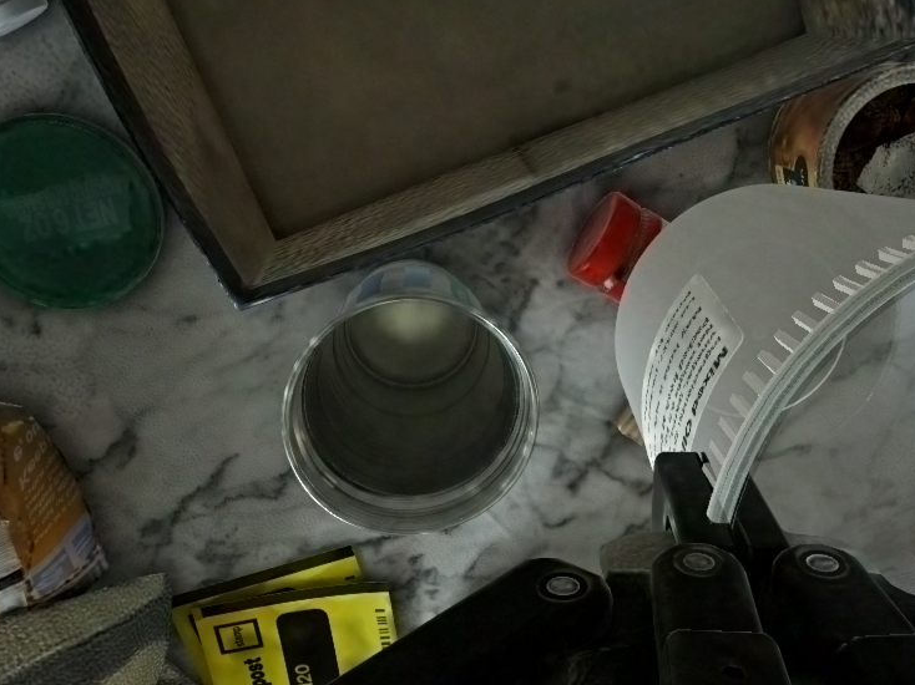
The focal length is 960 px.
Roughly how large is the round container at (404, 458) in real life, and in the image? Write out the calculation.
Actual size ~ 9.7 cm
Edges: (317, 503), (498, 322)
Size in pixels = sqrt((498 - 317)**2 + (503 - 322)**2) = 256 px
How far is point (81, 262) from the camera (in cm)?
43.9
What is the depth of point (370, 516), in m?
0.38
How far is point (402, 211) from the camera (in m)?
0.41
